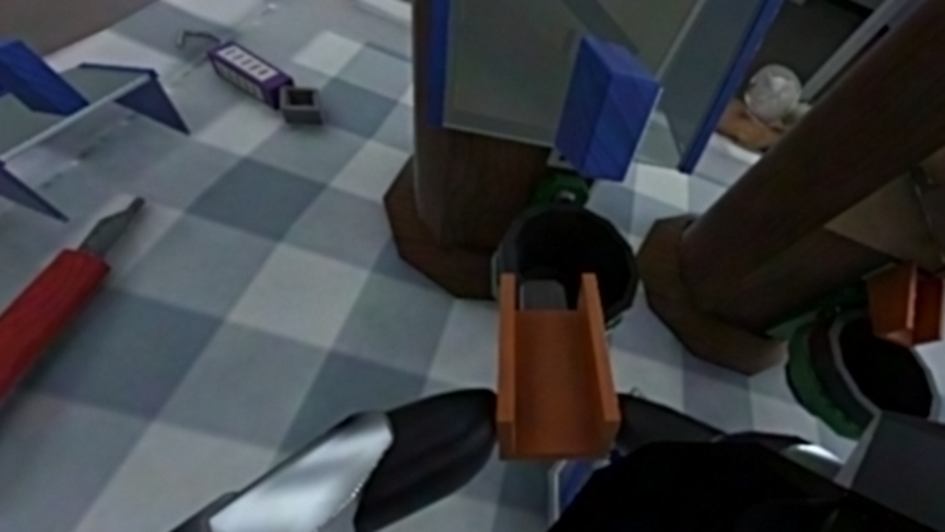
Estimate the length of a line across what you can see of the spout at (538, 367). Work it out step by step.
True span: about 2.2 cm
Edge pixels: (499, 367), (610, 367)
Span in the image = 610 - 499 = 111 px
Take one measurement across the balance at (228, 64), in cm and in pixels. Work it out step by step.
True span: about 11.9 cm
Edge pixels: (177, 35), (322, 118)
Span in the image = sqrt((322 - 177)^2 + (118 - 35)^2) = 167 px
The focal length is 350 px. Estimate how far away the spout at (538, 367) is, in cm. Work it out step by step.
Depth = focal length * true span / span in the image = 350 * 2.2 / 111 = 6.9 cm
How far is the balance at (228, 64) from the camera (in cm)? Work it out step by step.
Depth = focal length * true span / span in the image = 350 * 11.9 / 167 = 24.9 cm
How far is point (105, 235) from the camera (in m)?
0.18
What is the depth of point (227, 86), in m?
0.26
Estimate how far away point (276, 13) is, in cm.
30.5
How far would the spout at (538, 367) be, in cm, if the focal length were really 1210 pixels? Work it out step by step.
Depth = focal length * true span / span in the image = 1210 * 2.2 / 111 = 24.0 cm
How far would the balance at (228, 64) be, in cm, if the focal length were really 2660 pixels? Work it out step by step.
Depth = focal length * true span / span in the image = 2660 * 11.9 / 167 = 189.5 cm
